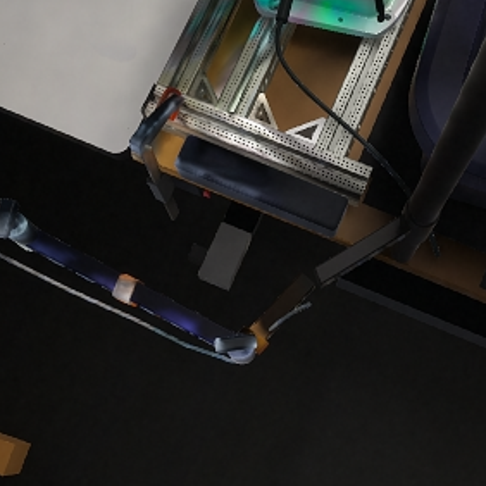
| depth of the long dark block located at (190, 164) (inches) | 29.8 |
| grip width for the long dark block located at (190, 164) (inches) | 2.1 |
| the long dark block located at (190, 164) longest dimension (inches) | 7.9 |
